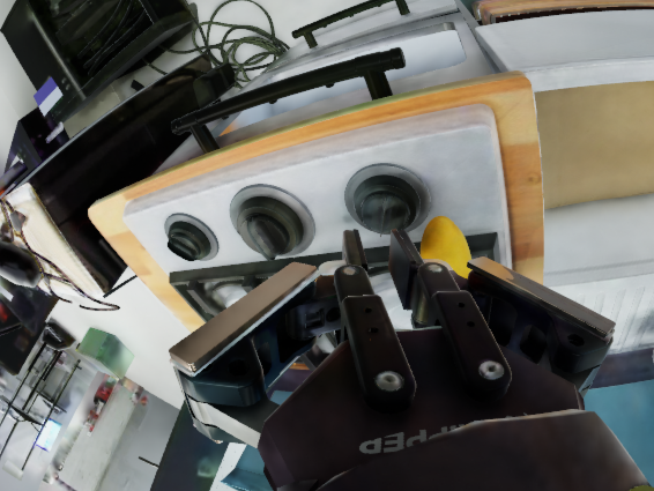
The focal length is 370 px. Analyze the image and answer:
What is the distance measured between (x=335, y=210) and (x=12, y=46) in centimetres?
116.1

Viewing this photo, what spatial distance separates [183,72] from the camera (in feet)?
2.196

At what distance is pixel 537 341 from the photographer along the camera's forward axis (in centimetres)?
11.3

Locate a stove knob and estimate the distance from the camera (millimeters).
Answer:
(379, 195), 191 millimeters

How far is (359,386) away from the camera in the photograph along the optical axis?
0.270ft

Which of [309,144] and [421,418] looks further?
[309,144]

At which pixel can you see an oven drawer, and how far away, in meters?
[415, 15], 0.439 meters

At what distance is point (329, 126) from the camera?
0.200 m

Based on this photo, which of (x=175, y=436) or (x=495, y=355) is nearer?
(x=495, y=355)

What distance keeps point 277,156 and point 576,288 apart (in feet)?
0.772

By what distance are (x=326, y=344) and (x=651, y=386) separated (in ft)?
1.004

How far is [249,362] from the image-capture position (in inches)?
3.42

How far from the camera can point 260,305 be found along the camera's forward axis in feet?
0.338

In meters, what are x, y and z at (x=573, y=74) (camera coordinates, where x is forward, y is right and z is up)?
(0.149, 0.130, 0.091)

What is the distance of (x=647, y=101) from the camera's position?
0.190 metres

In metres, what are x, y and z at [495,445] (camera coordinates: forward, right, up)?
(0.040, 0.022, -0.026)

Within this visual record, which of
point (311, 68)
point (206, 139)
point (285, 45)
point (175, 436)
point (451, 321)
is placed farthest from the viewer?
point (285, 45)

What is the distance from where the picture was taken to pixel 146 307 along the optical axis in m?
1.763

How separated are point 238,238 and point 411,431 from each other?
0.217 meters
